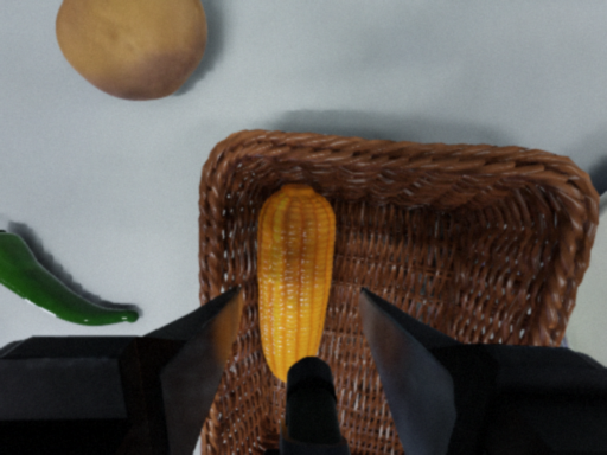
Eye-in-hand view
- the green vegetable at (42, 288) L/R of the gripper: left
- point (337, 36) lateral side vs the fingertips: right
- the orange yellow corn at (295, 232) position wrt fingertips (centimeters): left by 0.3, then up by 3.0, then forward by 1.5
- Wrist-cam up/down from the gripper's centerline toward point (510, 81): up
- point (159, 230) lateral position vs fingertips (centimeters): left by 12.4
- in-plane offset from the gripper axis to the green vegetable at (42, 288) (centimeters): left by 23.5, then down by 4.6
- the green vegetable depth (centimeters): 23.0
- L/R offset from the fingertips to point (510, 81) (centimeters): right by 13.3
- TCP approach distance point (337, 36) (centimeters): 8.5
